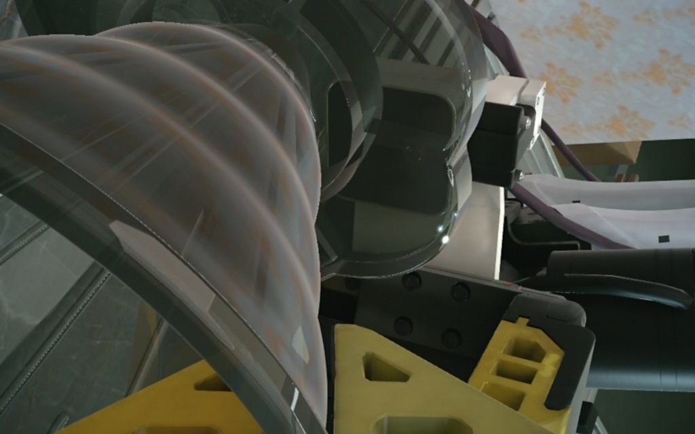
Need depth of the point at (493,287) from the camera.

Approx. 0.252m

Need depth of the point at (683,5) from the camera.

Approx. 0.782m

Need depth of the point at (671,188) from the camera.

Approx. 0.515m

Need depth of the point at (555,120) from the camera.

Approx. 0.972m

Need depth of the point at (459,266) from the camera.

Approx. 0.278m

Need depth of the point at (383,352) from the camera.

Approx. 0.101m

